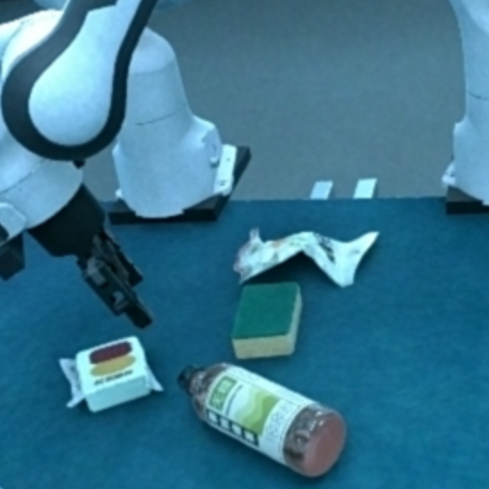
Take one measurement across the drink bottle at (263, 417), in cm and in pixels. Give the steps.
Real size ≈ 6.3 cm
Edges: (250, 445), (280, 385)
Size in pixels = √((280 - 250)² + (445 - 385)²) = 67 px
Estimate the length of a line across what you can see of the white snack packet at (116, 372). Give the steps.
Real size ≈ 8.5 cm
Edges: (71, 386), (146, 363)
Size in pixels = √((146 - 71)² + (386 - 363)²) = 78 px
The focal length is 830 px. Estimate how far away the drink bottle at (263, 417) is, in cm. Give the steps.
Distance from the camera = focal length · real size / size in pixels = 830 · 6.3 / 67 = 78.0 cm
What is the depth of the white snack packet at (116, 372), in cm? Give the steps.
Distance from the camera = focal length · real size / size in pixels = 830 · 8.5 / 78 = 90.4 cm
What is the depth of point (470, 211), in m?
1.11
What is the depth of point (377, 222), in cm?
113.4
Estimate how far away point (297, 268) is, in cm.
107.4
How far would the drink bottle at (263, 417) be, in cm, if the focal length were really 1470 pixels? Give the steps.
Distance from the camera = focal length · real size / size in pixels = 1470 · 6.3 / 67 = 138.2 cm
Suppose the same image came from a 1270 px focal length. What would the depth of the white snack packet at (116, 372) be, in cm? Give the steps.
Distance from the camera = focal length · real size / size in pixels = 1270 · 8.5 / 78 = 138.4 cm
